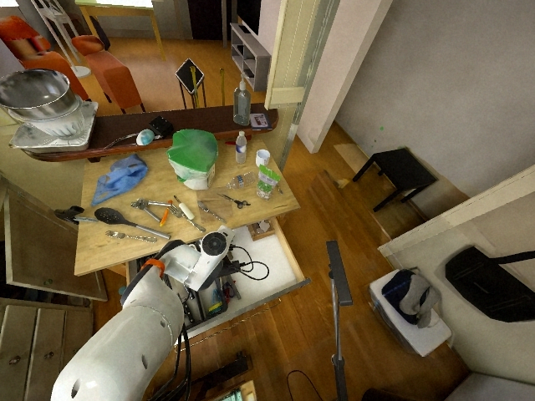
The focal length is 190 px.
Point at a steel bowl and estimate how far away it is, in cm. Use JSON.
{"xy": [24, 89], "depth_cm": 80.1}
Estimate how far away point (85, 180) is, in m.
0.985
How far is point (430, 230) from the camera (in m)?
1.520
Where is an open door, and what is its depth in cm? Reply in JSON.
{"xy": [38, 241], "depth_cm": 105.3}
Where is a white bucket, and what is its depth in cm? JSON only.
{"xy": [188, 160], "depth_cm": 86.0}
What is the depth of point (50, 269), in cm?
104.7
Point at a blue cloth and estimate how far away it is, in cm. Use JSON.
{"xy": [114, 186], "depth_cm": 97.1}
